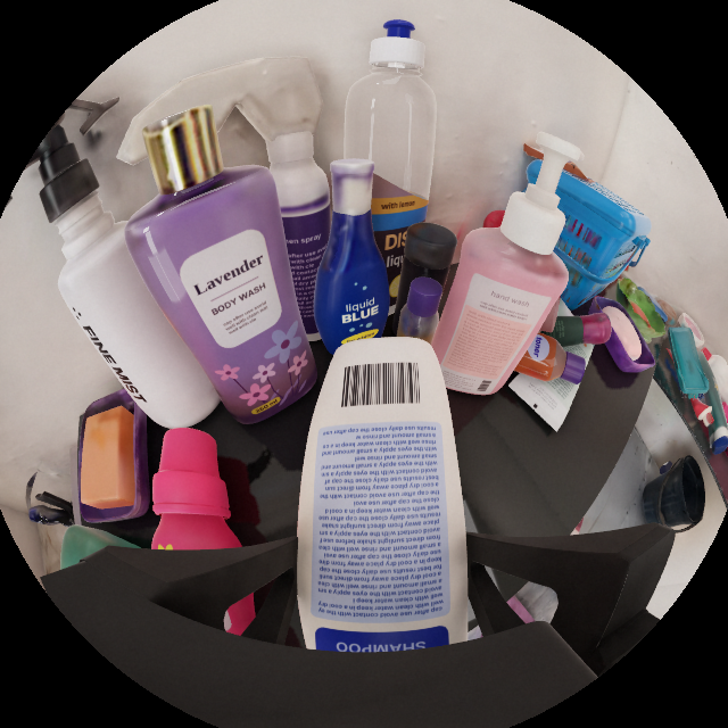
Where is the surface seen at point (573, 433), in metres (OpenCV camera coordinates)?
(0.184, 0.061, 0.181)

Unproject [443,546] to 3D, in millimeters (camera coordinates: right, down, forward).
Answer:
(26, 60, 72)

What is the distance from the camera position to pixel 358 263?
154 millimetres

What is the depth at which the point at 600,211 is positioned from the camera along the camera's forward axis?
16.3 centimetres

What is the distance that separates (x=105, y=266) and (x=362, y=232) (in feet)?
0.45

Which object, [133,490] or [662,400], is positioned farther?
[662,400]

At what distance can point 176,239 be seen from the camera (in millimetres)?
71

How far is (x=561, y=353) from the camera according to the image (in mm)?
184

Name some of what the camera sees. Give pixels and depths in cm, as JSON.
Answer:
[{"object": "blue bottle", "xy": [347, 265], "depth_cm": 15.3}, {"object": "purple bottle", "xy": [191, 247], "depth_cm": 7.7}, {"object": "white shampoo bottle", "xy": [377, 491], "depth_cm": 8.3}, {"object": "pink pump bottle", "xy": [484, 341], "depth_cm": 15.4}]

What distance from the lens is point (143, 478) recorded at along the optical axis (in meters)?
0.14

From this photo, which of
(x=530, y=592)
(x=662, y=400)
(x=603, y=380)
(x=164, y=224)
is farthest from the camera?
(x=662, y=400)

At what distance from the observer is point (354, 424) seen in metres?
0.10

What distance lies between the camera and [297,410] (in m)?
0.19

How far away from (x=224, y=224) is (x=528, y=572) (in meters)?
0.14

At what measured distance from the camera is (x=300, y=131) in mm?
107

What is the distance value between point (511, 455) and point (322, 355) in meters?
0.17

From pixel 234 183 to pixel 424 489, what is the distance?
126mm

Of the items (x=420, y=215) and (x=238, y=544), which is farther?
(x=420, y=215)
